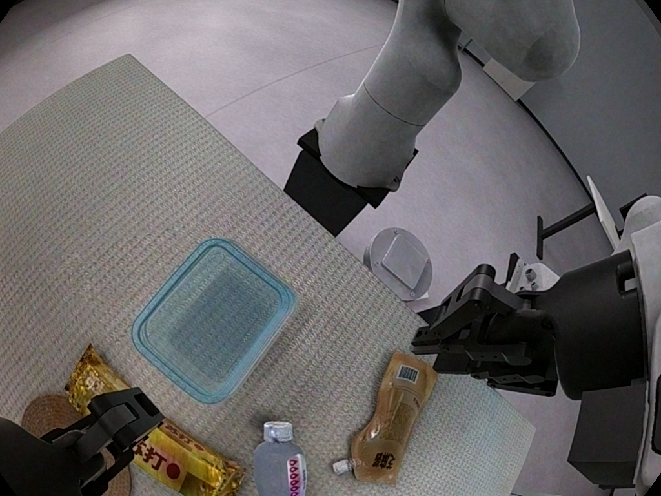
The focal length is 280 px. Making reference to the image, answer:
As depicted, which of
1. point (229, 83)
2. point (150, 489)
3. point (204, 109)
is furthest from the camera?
point (229, 83)

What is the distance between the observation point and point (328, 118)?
0.41 m

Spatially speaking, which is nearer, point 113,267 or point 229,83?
point 113,267

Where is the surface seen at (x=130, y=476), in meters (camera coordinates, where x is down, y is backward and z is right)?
(0.253, -0.170, -0.221)

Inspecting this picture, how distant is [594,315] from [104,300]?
1.348ft

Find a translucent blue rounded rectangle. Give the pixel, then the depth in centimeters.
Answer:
[219,316], 24.0 centimeters

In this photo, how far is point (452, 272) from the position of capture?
147.0 centimetres

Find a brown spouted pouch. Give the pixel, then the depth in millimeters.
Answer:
[401,400], 303 millimeters

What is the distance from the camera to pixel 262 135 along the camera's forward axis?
4.351 ft

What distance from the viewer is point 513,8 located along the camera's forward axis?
0.13 m

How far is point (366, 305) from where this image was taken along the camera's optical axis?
368 millimetres

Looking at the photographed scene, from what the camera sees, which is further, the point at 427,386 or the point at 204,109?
the point at 204,109

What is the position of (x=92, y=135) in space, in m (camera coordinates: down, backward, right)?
(-0.177, -0.294, -0.376)

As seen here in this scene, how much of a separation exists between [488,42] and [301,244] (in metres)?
0.33

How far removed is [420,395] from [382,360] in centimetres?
7.5

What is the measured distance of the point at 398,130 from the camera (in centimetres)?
33.5

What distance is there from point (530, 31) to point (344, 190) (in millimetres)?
346

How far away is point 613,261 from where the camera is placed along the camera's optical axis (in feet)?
0.27

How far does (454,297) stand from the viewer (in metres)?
0.15
